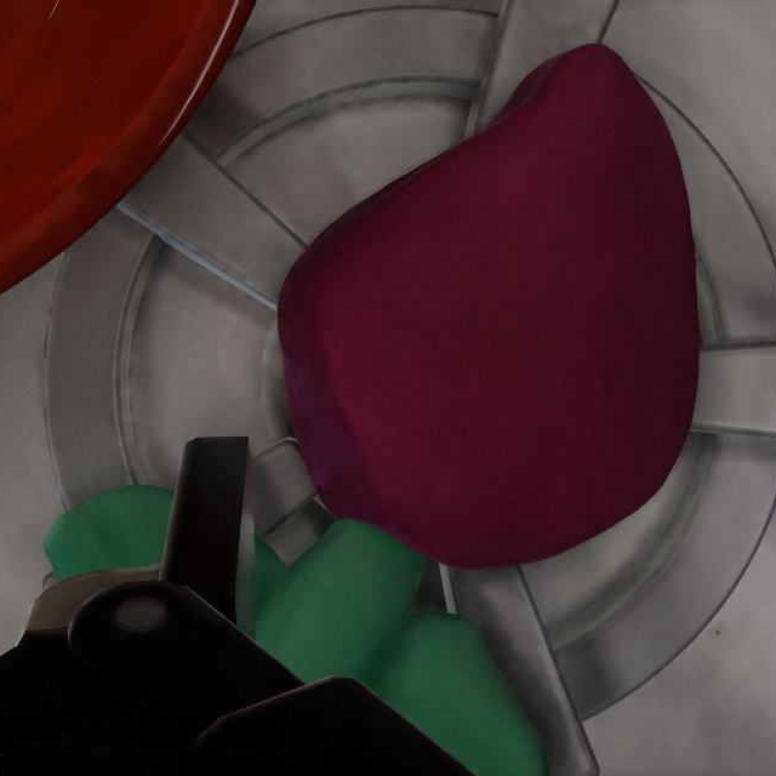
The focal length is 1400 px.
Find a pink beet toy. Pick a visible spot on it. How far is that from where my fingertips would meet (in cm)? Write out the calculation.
Where the fingertips would meet: pixel (564, 472), depth: about 16.9 cm
Pink beet toy: pixel (497, 366), depth: about 19.5 cm
Ahead = object depth - fingertip depth = 19.5 - 16.9 = 2.6 cm
Right of the fingertips: about -0.5 cm
Down from the fingertips: about -1.3 cm
Straight-line distance = sqrt(ahead^2 + right^2 + down^2) = sqrt(2.6^2 + (-0.5)^2 + (-1.3)^2) = 2.9 cm
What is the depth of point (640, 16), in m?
0.26
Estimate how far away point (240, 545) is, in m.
0.13
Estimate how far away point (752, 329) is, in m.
0.24
